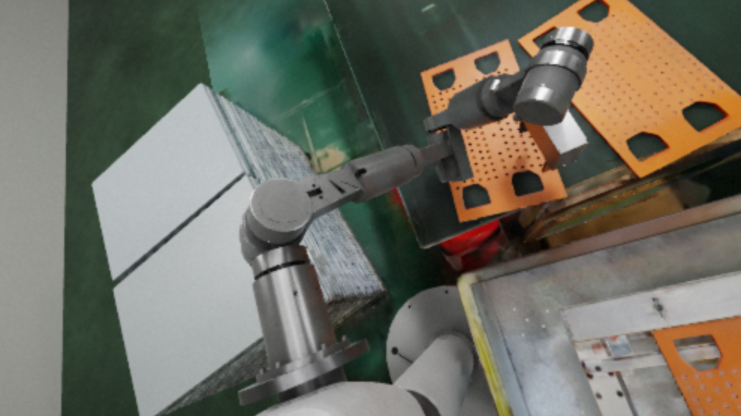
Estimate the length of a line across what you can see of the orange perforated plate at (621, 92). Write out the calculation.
Real size ~ 44.4 cm
Edges: (573, 4), (700, 147)
Size in the image = sqrt((700 - 573)**2 + (147 - 4)**2) = 191 px
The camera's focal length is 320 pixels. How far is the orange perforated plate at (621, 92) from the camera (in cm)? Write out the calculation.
Distance = focal length * real size / size in the image = 320 * 44.4 / 191 = 74.4 cm
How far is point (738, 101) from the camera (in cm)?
63.7
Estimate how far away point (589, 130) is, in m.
0.73
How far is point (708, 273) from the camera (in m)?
0.73
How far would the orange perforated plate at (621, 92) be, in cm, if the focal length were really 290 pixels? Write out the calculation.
Distance = focal length * real size / size in the image = 290 * 44.4 / 191 = 67.4 cm
